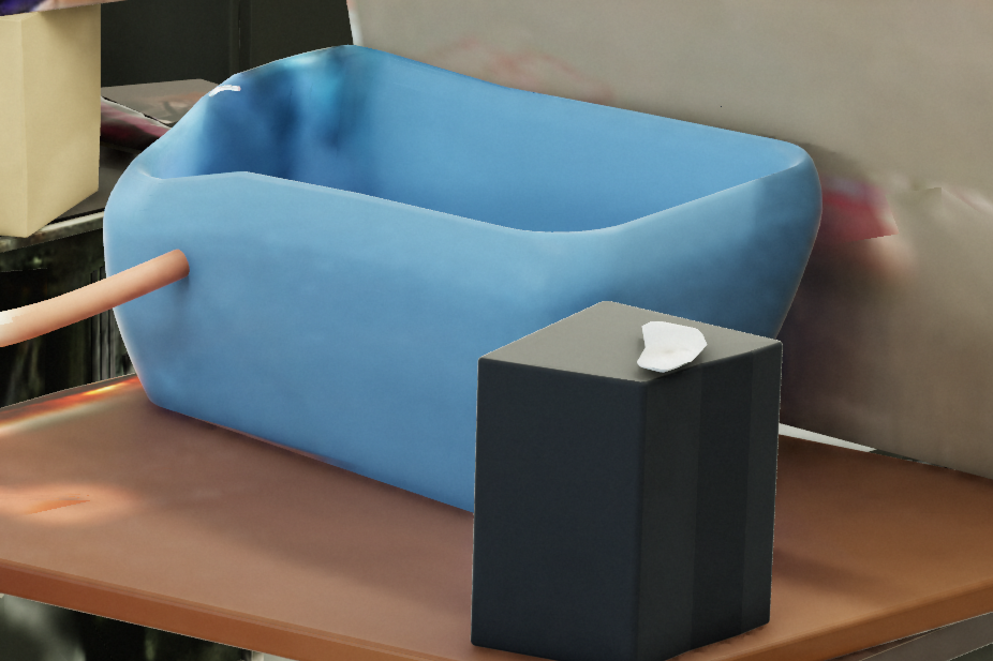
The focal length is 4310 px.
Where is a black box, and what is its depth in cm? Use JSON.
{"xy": [572, 432], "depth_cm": 196.9}
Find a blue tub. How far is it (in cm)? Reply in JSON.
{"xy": [396, 216], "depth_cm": 217.1}
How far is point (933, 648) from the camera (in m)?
2.123
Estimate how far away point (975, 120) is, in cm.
220.9
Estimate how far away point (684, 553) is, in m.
2.000
